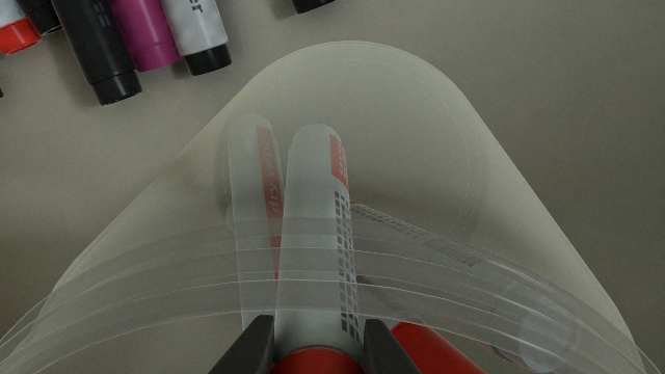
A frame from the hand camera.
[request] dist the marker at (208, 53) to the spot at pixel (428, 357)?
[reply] 11.9 centimeters
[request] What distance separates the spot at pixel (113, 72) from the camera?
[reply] 19.2 centimeters
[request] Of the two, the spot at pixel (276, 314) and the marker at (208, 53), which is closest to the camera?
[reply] the spot at pixel (276, 314)
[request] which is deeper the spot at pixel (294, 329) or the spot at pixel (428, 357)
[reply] the spot at pixel (428, 357)
